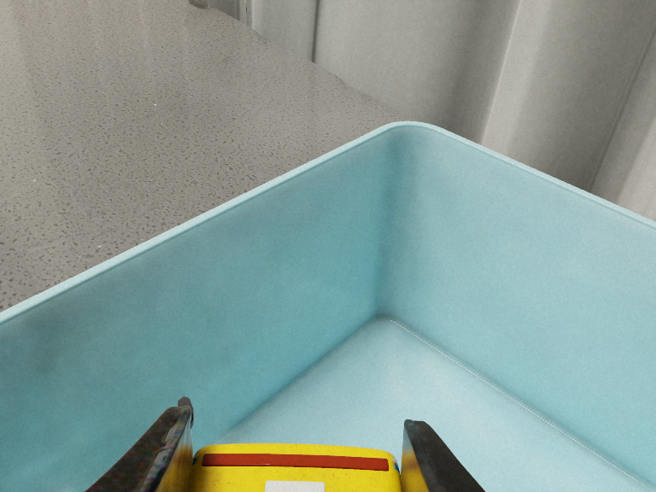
How far from the camera would you say the surface at x=278, y=133 is, in cm? Format: JSON
Answer:
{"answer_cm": 43.8}
From this vantage point, how far off is the surface at x=343, y=402, in cm? Format: JSON
Answer:
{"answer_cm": 25.1}
Is the camera closer to the surface at x=47, y=322 than to the surface at x=283, y=288? Format: JSON
Answer:
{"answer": true}
Tell me the distance from the viewpoint to the surface at x=355, y=377. (Unit: cm) Format: JSON
Answer:
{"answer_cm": 26.2}
How far into the scene is the surface at x=550, y=21, counting from the camera, in cm? Format: JSON
Answer:
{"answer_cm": 35.6}
How far is the surface at x=603, y=427 from where the picture was taken, in cm? Format: JSON
Answer:
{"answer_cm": 23.5}
